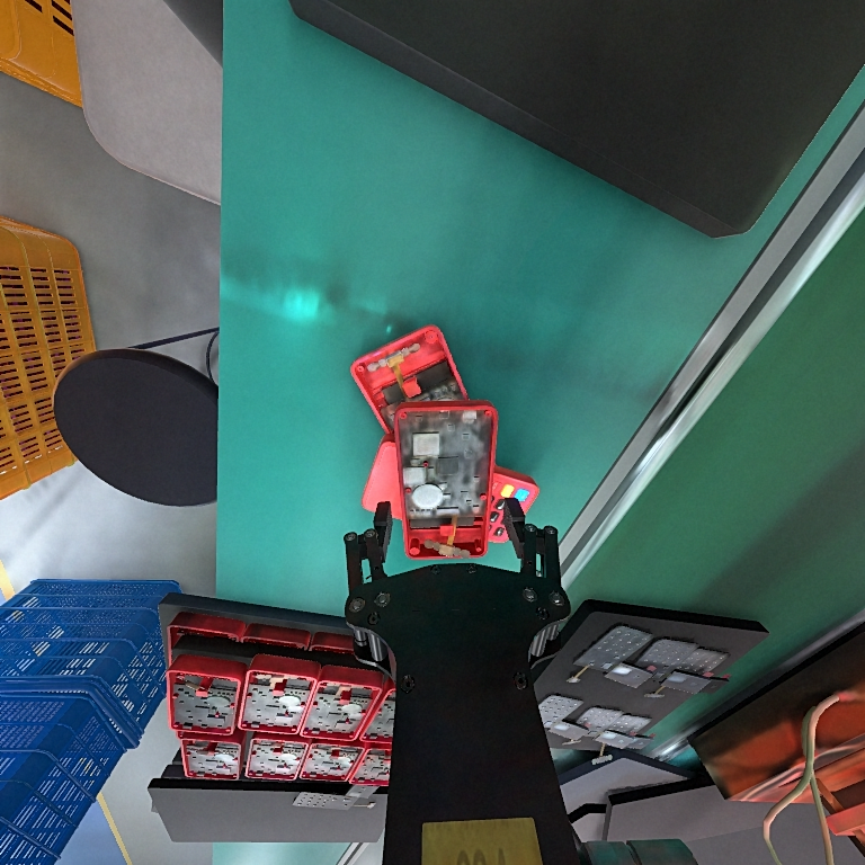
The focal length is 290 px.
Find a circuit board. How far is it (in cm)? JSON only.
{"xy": [704, 660], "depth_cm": 36.8}
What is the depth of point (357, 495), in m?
0.24
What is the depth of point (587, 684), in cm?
38.7
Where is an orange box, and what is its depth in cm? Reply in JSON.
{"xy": [778, 740], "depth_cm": 39.1}
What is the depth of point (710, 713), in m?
0.48
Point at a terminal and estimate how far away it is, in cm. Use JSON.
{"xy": [462, 440], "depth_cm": 18.2}
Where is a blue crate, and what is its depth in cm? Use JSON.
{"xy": [98, 674], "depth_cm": 100.2}
